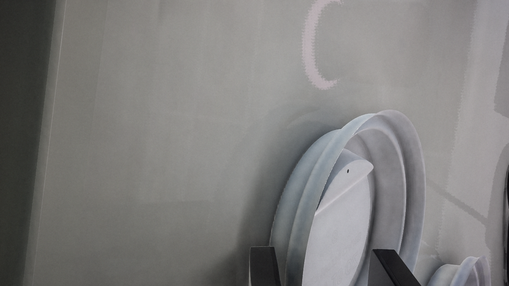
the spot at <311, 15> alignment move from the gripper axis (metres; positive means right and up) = -0.001, 0.075
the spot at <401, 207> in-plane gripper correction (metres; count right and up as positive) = 0.042, 0.000
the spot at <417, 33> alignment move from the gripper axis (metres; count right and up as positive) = 0.054, 0.068
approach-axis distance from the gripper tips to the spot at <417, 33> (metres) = 0.095
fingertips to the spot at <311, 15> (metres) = 0.080
